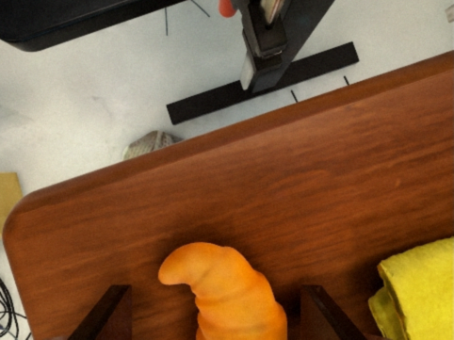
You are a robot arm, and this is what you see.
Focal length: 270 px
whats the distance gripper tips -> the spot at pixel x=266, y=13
6.7 inches from the fingertips.

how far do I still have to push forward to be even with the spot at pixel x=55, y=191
Estimated 0.2 inches.

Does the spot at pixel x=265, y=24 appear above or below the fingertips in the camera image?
In the camera image, the spot at pixel x=265, y=24 is above the fingertips.

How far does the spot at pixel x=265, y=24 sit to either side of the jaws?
Estimate: 1.4 inches right.

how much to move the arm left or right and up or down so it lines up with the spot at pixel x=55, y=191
Roughly 2.6 inches left and 1.7 inches up.

